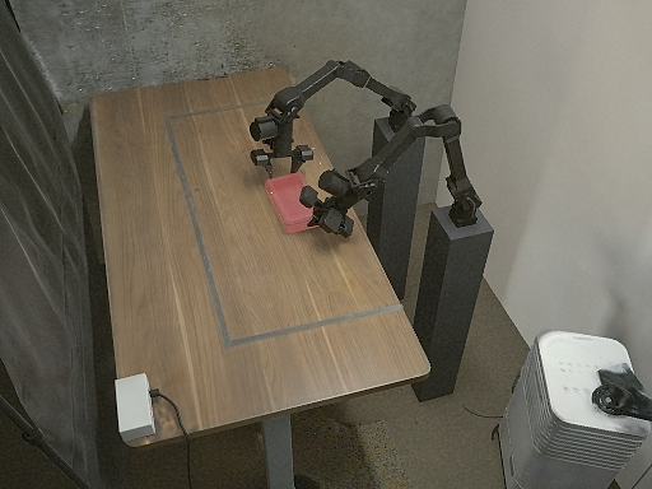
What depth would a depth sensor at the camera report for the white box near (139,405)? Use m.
1.51
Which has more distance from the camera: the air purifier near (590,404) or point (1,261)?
air purifier near (590,404)
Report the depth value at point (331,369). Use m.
1.64
